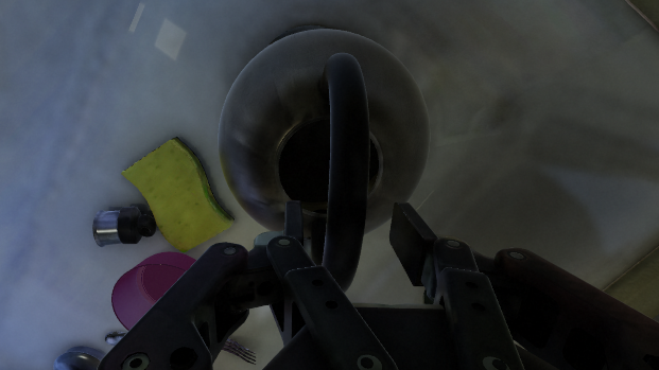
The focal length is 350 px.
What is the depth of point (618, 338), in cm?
8.3
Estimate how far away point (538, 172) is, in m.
0.316
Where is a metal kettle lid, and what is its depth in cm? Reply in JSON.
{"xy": [75, 368], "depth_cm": 48.4}
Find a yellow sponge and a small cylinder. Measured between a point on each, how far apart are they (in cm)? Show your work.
Yellow sponge: pixel (187, 212), depth ≈ 38.8 cm
Small cylinder: pixel (127, 232), depth ≈ 38.3 cm
Offset across the image ≈ 6.8 cm
Depth offset = 38.8 − 38.3 = 0.5 cm
Straight-line distance = √(offset across the image² + depth offset²) = √(6.8² + 0.5²) = 6.8 cm
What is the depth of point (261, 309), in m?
0.468
